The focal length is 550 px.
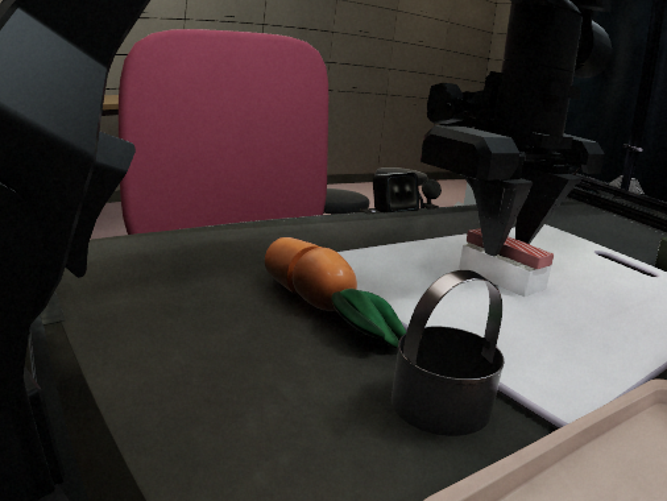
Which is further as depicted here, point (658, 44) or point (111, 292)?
point (658, 44)

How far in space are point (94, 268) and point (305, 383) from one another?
9.31 inches

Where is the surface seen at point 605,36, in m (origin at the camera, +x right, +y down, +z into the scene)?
(0.235, -0.199, 0.420)

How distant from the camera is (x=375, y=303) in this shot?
0.355 m

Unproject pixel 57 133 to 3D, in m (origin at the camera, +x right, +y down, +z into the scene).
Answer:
(-0.072, -0.031, 0.128)

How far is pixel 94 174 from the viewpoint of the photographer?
0.141m

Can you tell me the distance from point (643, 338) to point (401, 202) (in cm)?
35.2

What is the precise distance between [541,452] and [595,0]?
1.129ft

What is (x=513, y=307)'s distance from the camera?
0.393m

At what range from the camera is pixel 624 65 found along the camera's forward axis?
0.988m

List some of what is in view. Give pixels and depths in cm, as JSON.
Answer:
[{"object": "steel biscuit cutter", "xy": [462, 385], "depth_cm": 24.3}, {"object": "orange carrot", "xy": [320, 284], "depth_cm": 36.1}]

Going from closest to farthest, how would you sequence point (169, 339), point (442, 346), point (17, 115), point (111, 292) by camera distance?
point (17, 115) < point (442, 346) < point (169, 339) < point (111, 292)

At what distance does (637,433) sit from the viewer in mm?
250

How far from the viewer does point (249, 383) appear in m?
0.289

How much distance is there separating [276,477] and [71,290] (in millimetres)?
249

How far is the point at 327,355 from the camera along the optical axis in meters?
0.323

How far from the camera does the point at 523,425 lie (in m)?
0.263

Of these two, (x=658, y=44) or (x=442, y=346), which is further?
(x=658, y=44)
